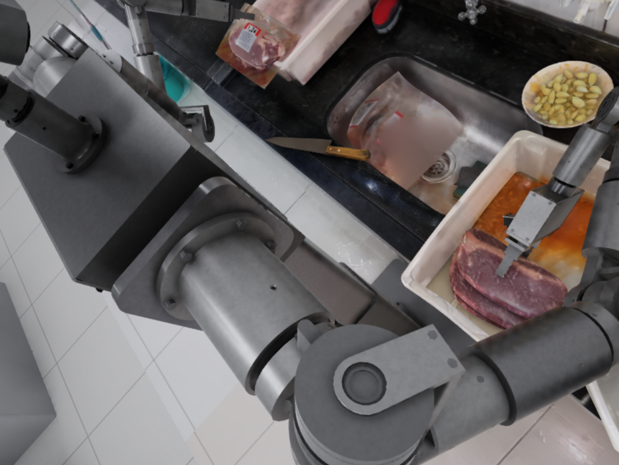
Question: Do you think pixel (243, 272) or the white bowl at (578, 67) is closer to the camera?
Answer: Pixel (243, 272).

Question: Let me know the depth of the clear plastic bag at (411, 138). Roughly is fine. Say it as you would aloud.
Answer: One hundred twenty-three centimetres.

Question: How far is the knife at (310, 143) from where the picture was taken? Roughly is fine. Say it as you would aloud.
Answer: One hundred eighteen centimetres.

